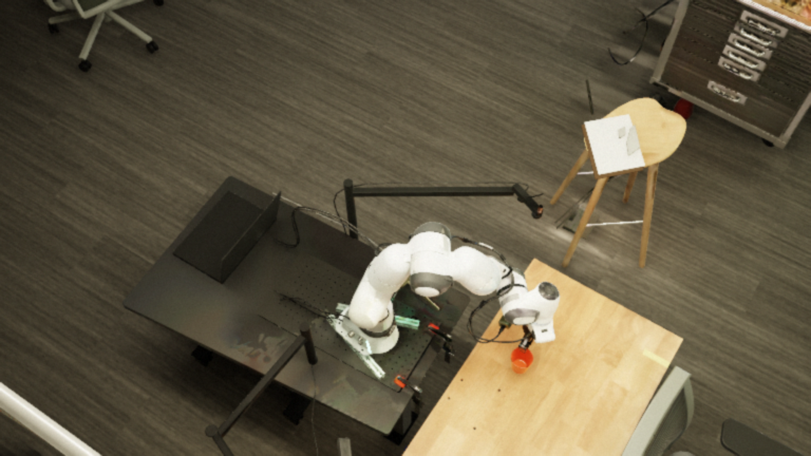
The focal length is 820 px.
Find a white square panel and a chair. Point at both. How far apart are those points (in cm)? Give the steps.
White square panel: at (619, 141), depth ≈ 327.7 cm
Chair: at (649, 434), depth ≈ 241.3 cm
Gap across the image ≈ 95.9 cm
Depth gap = 327.7 - 241.3 = 86.4 cm
Total distance = √(gap across the image² + depth gap²) = √(95.9² + 86.4²) = 129.1 cm
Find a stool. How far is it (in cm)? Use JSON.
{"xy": [666, 134], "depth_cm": 332.9}
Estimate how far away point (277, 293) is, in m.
3.016
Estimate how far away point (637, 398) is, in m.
2.802
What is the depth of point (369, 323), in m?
2.523
